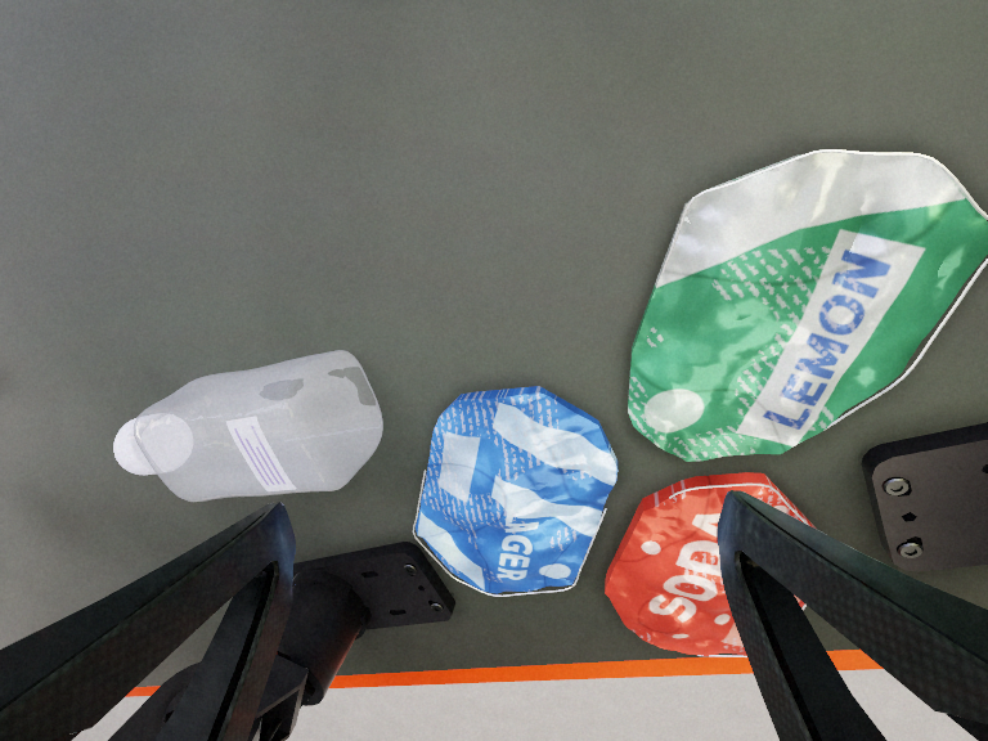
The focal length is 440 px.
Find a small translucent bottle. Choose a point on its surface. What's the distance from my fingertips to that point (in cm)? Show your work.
Where the fingertips would meet: at (501, 523), depth ≈ 9.7 cm
Small translucent bottle: at (319, 412), depth ≈ 21.1 cm
Forward = object depth - fingertip depth = 21.1 - 9.7 = 11.4 cm
Right of the fingertips ≈ -8.5 cm
Down from the fingertips ≈ -1.4 cm
Total distance = √(forward² + right² + down²) = √(11.4² + (-8.5)² + (-1.4)²) = 14.3 cm
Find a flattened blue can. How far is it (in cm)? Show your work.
Position in the image: (543, 501)
Edge pixels: (428, 462), (601, 519)
Span in pixels = √((601 - 428)² + (519 - 462)²) = 182 px
Actual span ≈ 10.7 cm
Distance = focal length × actual span / span in pixels = 440 × 10.7 / 182 = 25.9 cm
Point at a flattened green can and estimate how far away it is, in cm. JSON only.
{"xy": [741, 350], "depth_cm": 18.6}
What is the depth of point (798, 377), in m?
0.182
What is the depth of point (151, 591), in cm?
6.4
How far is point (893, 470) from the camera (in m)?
0.193
